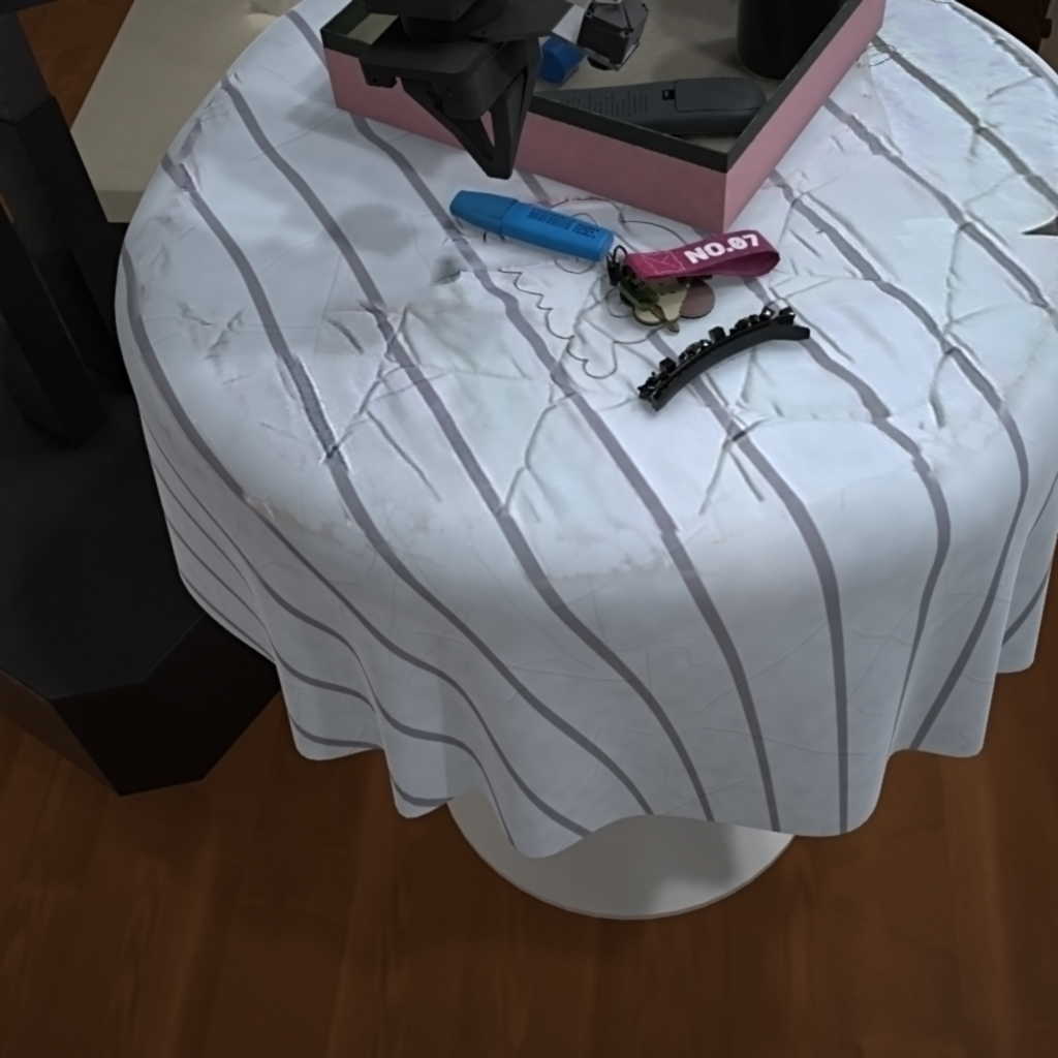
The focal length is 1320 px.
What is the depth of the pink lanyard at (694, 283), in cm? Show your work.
Actual size ≈ 4.3 cm
Edges: (690, 243), (699, 318)
Apparent size = √((699 − 690)² + (318 − 243)²) = 76 px
Distance from the camera = focal length × actual size ÷ apparent size = 1320 × 4.3 ÷ 76 = 74.7 cm
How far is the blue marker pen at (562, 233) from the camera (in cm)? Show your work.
Actual size ≈ 6.7 cm
Edges: (504, 216), (610, 248)
Apparent size = √((610 − 504)² + (248 − 216)²) = 111 px
Distance from the camera = focal length × actual size ÷ apparent size = 1320 × 6.7 ÷ 111 = 79.7 cm
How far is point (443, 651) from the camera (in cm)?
73.2
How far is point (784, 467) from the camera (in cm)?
67.2
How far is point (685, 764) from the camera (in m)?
0.803
